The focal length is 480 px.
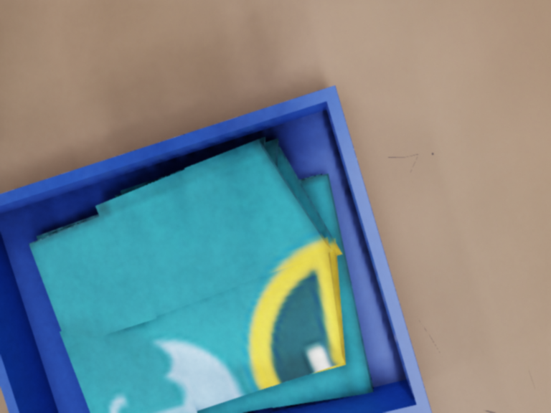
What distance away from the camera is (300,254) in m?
0.325

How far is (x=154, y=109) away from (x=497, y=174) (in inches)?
9.98

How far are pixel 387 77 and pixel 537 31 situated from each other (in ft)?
0.343

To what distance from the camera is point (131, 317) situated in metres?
0.342

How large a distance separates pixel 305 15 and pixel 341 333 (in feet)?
0.750

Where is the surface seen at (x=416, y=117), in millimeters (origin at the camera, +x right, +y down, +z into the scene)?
(100, -63, 340)

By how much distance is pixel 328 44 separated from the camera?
13.53 inches

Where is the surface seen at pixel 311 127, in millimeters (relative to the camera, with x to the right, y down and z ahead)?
(26, -56, 344)

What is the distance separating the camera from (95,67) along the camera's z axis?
36.3 cm

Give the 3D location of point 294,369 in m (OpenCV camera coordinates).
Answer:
(0.013, 0.116, 0.339)

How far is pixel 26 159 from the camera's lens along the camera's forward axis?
374 millimetres

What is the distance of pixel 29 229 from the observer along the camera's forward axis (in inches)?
14.65

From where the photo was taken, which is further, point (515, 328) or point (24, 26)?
point (24, 26)

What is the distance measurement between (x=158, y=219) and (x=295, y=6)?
7.11 inches

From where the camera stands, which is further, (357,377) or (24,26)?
(24,26)

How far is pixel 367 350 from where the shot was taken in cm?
35.0

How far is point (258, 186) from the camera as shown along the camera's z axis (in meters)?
0.325

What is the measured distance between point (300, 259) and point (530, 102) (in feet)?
0.634

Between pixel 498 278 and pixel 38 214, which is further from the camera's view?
pixel 38 214

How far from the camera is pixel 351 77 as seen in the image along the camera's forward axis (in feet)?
1.126

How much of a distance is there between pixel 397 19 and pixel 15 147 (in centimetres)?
30.4
